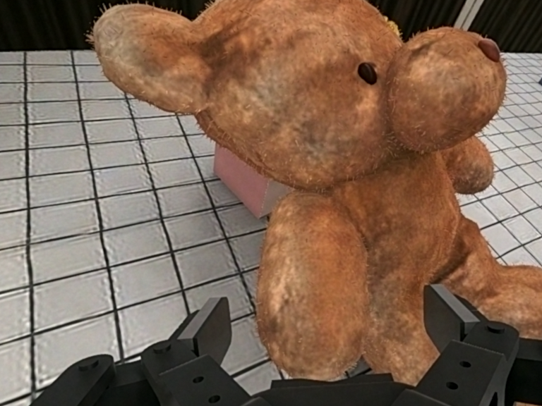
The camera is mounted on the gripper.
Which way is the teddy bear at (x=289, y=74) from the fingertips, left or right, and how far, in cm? From here, 1.8cm to the left.
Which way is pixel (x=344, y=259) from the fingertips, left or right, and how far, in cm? From here, 1.1cm to the right.
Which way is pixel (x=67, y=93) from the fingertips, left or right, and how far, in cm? From here, 28.9cm to the left.
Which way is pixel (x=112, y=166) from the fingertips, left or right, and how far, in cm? From here, 20.6cm to the left.
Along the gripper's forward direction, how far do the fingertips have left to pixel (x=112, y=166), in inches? Roughly 7.5in.
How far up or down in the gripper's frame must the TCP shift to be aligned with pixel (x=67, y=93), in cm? The gripper should go 14.3cm up.
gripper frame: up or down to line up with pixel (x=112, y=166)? The gripper should go up.
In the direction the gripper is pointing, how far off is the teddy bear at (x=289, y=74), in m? About 0.029m.
